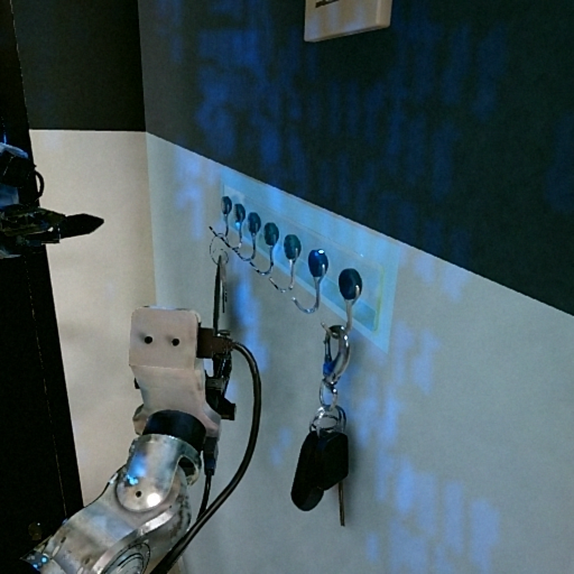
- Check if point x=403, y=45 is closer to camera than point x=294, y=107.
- Yes.
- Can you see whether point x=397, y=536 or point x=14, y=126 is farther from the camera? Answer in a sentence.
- Point x=14, y=126 lies farther out.
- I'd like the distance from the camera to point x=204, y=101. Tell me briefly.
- About 57.7 centimetres from the camera.
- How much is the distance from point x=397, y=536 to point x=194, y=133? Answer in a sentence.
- My estimate is 52.7 centimetres.
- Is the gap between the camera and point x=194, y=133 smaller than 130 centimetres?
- Yes.
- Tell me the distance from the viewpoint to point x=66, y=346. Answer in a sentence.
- I'd estimate 110.6 centimetres.
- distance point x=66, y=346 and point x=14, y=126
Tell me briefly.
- 47.6 centimetres or so.
